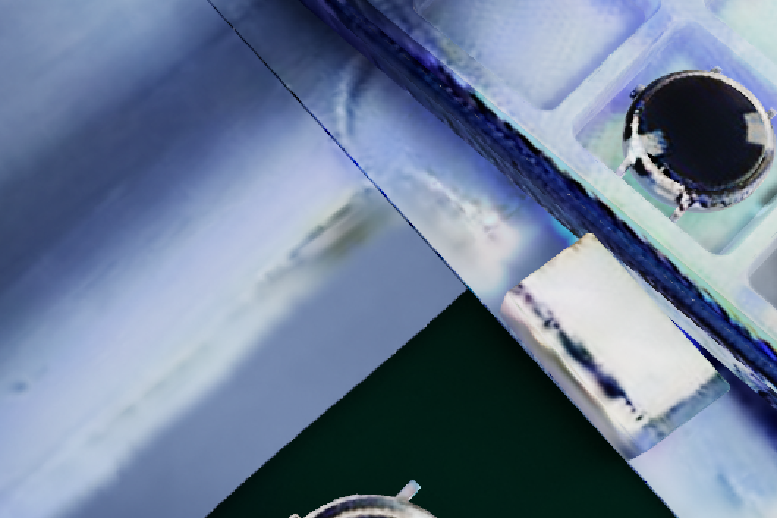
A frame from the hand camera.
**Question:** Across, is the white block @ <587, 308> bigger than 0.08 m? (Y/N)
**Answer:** N.

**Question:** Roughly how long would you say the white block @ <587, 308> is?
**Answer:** Roughly 0.058 m at its longest.

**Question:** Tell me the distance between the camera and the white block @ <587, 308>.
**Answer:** Approximately 0.284 m.

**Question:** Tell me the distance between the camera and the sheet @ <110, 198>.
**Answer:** Around 0.322 m.

